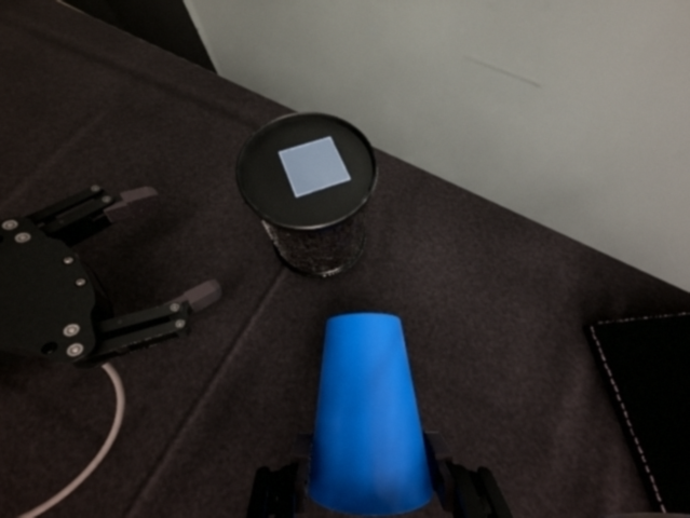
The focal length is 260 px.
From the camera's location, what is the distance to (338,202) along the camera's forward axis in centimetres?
15.4

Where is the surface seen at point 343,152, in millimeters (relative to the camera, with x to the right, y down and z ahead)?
(0, -67, 166)

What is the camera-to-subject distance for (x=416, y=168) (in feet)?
0.918

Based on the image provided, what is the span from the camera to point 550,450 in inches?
7.75

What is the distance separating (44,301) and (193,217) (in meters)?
0.141

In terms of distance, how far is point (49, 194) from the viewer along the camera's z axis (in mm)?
262

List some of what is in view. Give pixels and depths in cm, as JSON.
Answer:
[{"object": "black mesh pen holder", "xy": [312, 181], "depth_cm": 15.7}, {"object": "blue cup", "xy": [378, 426], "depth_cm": 11.8}]

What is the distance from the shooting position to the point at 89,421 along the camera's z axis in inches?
7.79

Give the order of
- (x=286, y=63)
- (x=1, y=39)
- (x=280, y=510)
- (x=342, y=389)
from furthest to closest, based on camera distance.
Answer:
1. (x=286, y=63)
2. (x=1, y=39)
3. (x=342, y=389)
4. (x=280, y=510)

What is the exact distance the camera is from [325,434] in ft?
0.408

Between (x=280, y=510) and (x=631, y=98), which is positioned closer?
(x=280, y=510)

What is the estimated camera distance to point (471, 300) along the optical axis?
23.4 centimetres

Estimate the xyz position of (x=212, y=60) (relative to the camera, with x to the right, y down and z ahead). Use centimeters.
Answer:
(-36.8, -55.0, 73.0)

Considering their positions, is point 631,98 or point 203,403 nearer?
point 203,403

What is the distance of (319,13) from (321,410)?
0.614 meters

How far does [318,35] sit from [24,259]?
0.576 meters

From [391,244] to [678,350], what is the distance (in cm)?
19.7

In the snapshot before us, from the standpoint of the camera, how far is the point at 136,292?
23.1 cm
